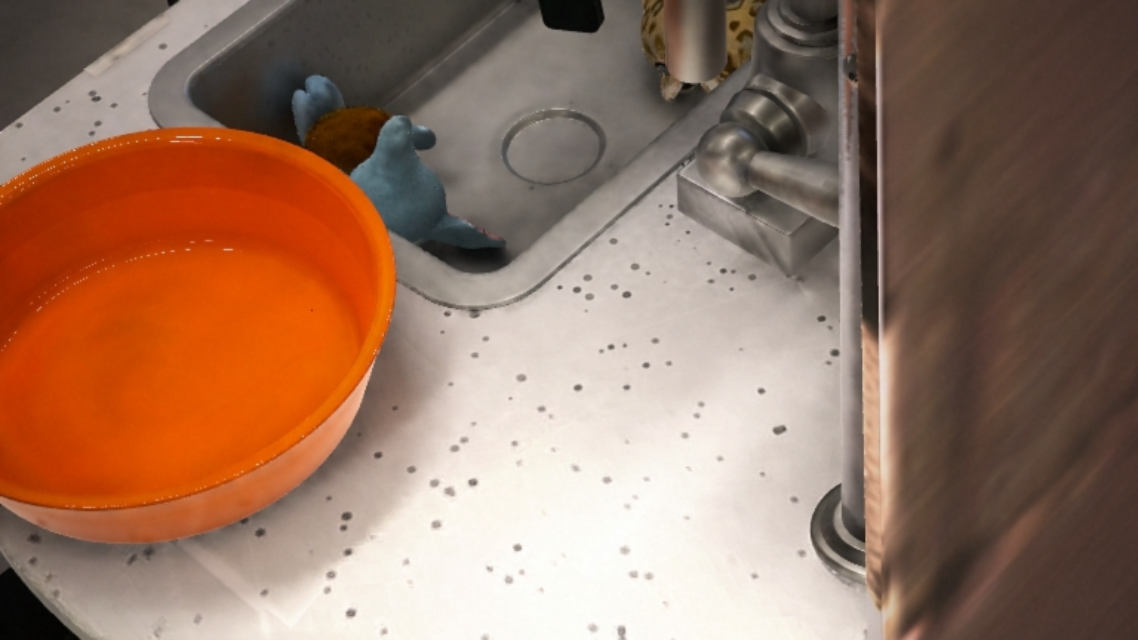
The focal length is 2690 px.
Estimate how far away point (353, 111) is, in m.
1.024
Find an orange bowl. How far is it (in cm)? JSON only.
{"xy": [263, 280], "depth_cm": 91.7}
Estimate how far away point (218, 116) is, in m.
1.008
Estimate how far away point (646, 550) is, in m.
0.830
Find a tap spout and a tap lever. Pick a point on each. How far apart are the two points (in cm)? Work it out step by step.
Tap spout: pixel (707, 42), depth ≈ 78.2 cm
Tap lever: pixel (734, 153), depth ≈ 86.8 cm
Offset across the image ≈ 3.0 cm
Depth offset = 86.8 - 78.2 = 8.6 cm
Straight-line distance = sqrt(offset across the image^2 + depth offset^2) = sqrt(3.0^2 + 8.6^2) = 9.1 cm
